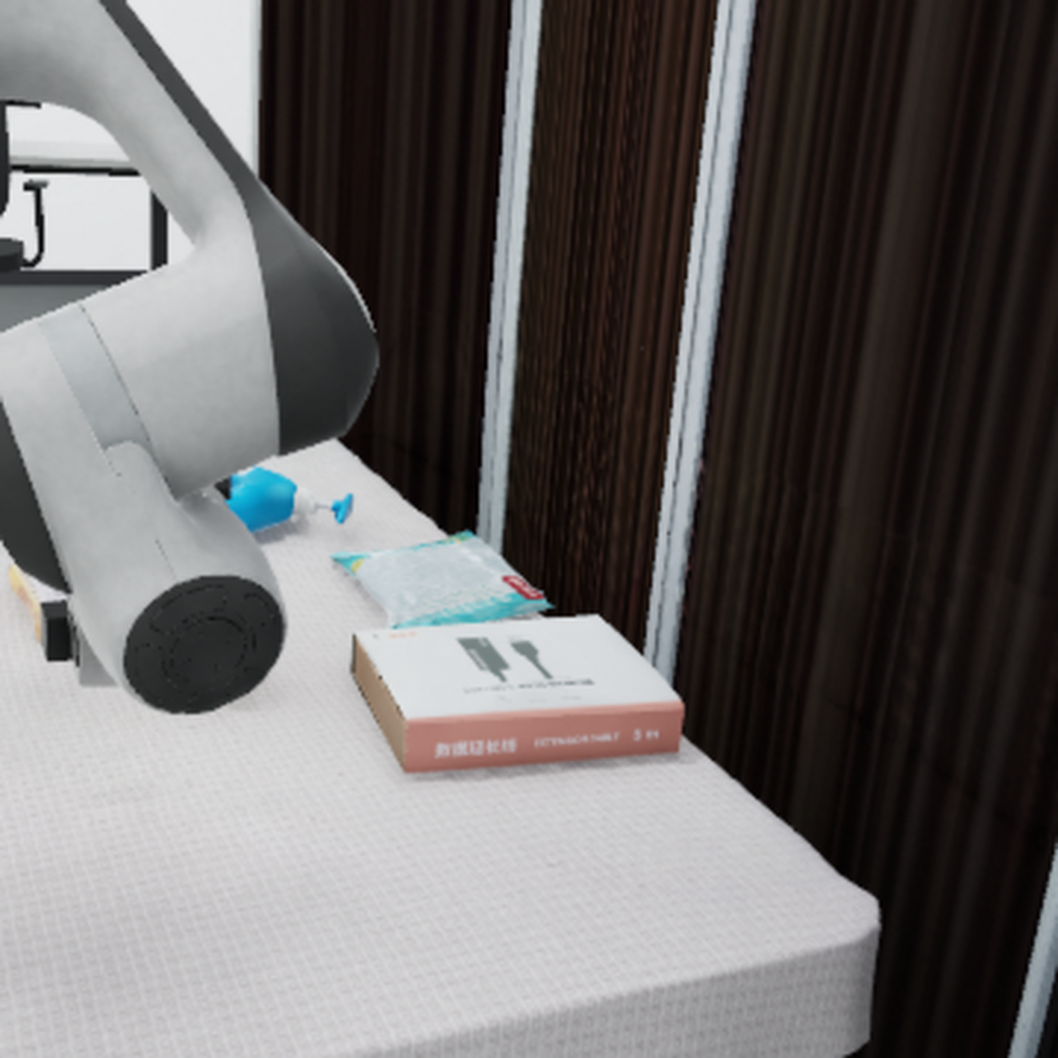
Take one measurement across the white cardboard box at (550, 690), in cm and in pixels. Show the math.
Real size: about 23.0 cm
Edge pixels: (367, 703), (666, 683)
Apparent size = sqrt((666 - 367)^2 + (703 - 683)^2) = 300 px
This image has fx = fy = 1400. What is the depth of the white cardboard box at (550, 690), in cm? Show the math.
Depth = focal length * real size / apparent size = 1400 * 23.0 / 300 = 107.3 cm
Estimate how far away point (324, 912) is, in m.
0.830
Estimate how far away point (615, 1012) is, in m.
0.779
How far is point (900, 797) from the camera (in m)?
1.195
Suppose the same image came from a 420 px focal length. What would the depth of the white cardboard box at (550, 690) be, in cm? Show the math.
Depth = focal length * real size / apparent size = 420 * 23.0 / 300 = 32.2 cm
